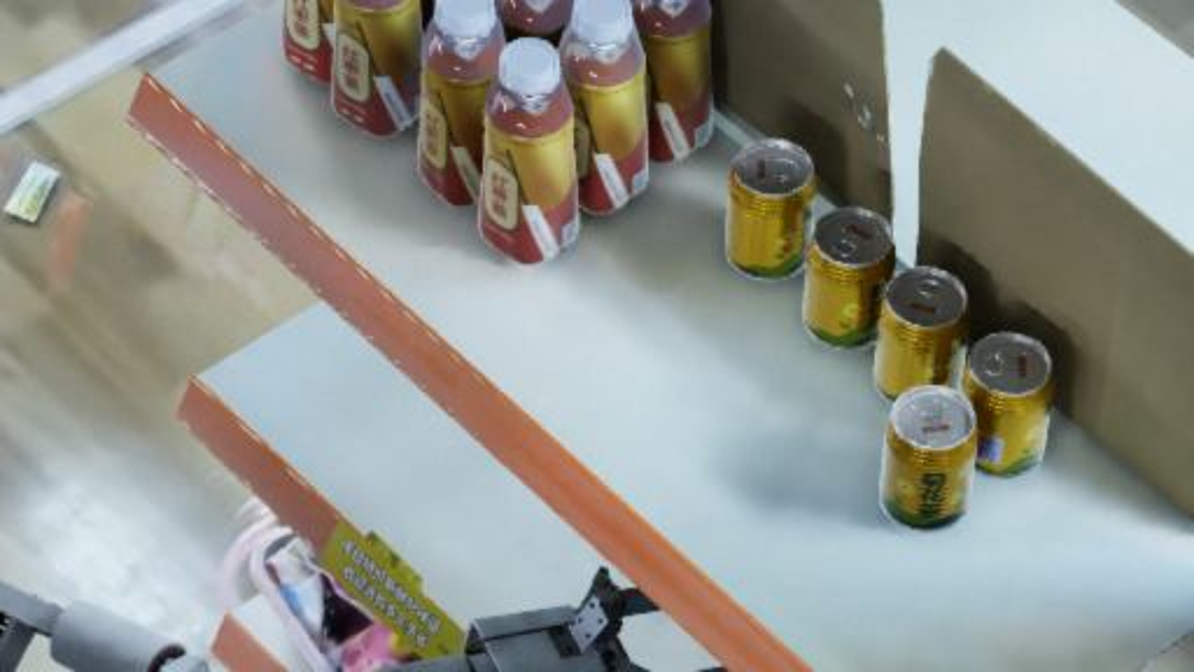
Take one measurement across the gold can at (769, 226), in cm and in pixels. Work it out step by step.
Physical span ~ 10.7 cm
Endpoints: (766, 281), (775, 138)
Span in the image = sqrt((775 - 766)**2 + (281 - 138)**2) = 143 px
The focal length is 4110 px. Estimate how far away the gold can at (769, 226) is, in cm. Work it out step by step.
Distance = focal length * physical span / span in the image = 4110 * 10.7 / 143 = 307.5 cm
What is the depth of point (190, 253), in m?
4.790
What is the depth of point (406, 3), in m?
3.043
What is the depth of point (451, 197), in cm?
307.1
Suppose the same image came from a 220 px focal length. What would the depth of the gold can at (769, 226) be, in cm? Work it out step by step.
Distance = focal length * physical span / span in the image = 220 * 10.7 / 143 = 16.5 cm
